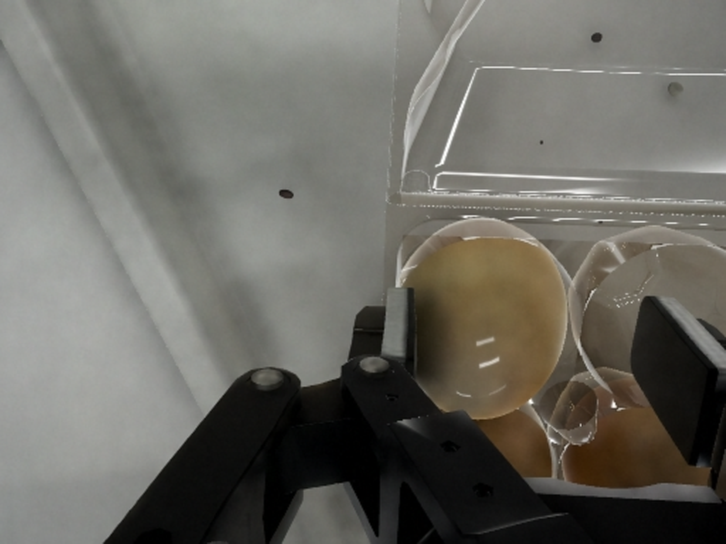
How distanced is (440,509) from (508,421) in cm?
10.6

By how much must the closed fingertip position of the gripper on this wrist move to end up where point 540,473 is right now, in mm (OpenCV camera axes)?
(8, 41, 10)

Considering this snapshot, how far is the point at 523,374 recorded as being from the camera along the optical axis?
152 mm

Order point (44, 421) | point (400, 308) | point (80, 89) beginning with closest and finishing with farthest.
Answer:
point (400, 308) → point (80, 89) → point (44, 421)

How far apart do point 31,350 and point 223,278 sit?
0.08 metres

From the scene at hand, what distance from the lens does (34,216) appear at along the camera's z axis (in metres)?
0.22

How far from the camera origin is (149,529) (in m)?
0.08

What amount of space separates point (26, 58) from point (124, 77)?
29 millimetres

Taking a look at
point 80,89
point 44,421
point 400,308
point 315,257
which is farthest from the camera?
point 44,421

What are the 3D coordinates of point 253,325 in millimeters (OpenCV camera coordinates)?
(-37, 18, 223)

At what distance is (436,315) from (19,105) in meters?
0.15

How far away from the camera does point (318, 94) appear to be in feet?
0.64

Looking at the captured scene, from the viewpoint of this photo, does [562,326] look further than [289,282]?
No

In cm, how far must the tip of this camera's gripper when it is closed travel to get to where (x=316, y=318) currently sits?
7.8

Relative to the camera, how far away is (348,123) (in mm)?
198

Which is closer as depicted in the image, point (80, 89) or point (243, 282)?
point (80, 89)

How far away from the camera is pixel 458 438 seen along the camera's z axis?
0.305 ft

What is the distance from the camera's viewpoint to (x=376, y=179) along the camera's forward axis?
20.4cm

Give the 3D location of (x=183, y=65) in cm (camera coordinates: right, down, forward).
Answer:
(-5.2, -6.0, 19.3)

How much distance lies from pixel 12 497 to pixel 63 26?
0.19 m

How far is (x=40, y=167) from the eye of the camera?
8.34 inches

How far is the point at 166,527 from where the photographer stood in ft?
0.27

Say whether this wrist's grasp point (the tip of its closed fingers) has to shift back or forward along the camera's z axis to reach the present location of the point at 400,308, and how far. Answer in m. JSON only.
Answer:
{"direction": "back", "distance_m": 0.021}

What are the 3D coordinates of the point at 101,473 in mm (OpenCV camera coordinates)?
(-101, 78, 256)

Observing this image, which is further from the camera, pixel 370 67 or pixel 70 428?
pixel 70 428

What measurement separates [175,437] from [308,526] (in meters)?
0.06

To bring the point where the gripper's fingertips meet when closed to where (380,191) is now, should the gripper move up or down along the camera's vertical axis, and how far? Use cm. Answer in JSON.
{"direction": "up", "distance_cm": 3.8}
